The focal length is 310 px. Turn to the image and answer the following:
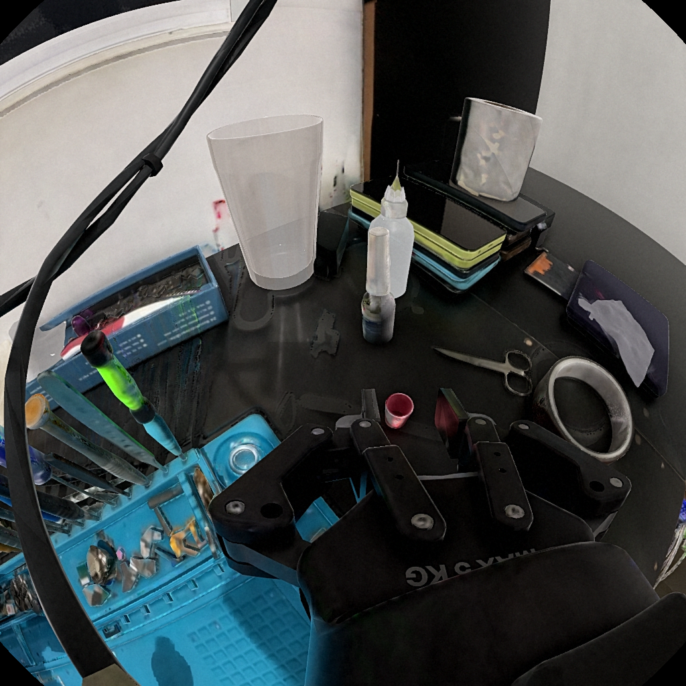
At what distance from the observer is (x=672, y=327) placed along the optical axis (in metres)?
0.255

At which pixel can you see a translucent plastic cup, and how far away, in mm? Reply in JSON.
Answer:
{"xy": [283, 214], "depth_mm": 211}

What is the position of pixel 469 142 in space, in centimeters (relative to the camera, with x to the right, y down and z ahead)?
(12.5, -19.9, 24.9)

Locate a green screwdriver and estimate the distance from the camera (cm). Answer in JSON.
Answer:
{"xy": [103, 351], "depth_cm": 8.6}

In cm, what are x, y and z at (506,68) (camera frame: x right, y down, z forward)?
(28.7, -48.3, 34.7)

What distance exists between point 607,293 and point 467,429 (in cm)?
30.5

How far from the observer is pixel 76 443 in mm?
92

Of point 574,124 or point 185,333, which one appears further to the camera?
point 574,124

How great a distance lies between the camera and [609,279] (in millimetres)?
284

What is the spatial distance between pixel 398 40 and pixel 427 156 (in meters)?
0.182

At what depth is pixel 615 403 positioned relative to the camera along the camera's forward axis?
181 millimetres

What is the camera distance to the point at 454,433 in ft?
0.431

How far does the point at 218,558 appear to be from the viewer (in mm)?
128

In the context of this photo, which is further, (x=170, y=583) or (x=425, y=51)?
(x=425, y=51)

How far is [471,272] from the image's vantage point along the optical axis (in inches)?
9.96

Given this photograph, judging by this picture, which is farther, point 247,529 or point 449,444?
point 449,444

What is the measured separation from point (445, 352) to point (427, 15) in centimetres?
40.4

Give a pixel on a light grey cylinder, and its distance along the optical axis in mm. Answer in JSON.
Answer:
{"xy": [480, 147], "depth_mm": 243}

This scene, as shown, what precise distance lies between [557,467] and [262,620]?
158 mm

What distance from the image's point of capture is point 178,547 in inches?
5.27
